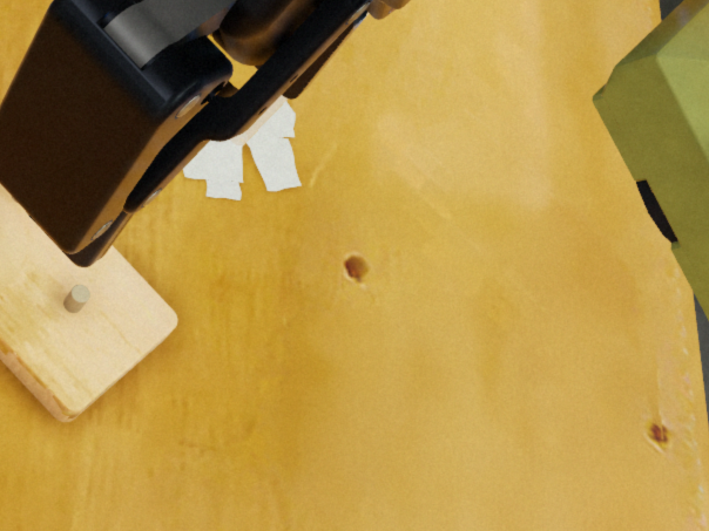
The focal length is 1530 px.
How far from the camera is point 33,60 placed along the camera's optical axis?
0.26 meters

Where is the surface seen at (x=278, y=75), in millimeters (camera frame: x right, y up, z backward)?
(-14, 36, -291)

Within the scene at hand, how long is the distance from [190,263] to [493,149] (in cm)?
14.6

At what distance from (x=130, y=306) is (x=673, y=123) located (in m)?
0.31

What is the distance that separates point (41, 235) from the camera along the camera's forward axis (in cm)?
48.4

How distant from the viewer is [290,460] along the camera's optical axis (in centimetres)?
50.4

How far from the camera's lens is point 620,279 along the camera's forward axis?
0.60 meters

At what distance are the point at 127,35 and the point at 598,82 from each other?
423mm

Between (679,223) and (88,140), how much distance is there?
105 millimetres

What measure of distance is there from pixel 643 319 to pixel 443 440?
11.3 centimetres

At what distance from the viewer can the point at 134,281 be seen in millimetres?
492

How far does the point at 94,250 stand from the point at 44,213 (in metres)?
0.05

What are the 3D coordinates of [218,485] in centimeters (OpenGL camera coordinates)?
(-4.4, -7.1, -48.8)

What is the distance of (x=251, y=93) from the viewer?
293 millimetres

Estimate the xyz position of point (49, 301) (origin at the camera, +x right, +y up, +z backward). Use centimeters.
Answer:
(-9.5, -1.1, -47.5)

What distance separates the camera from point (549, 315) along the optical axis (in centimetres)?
58.1

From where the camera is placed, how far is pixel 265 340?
519 millimetres

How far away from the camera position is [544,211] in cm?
60.2
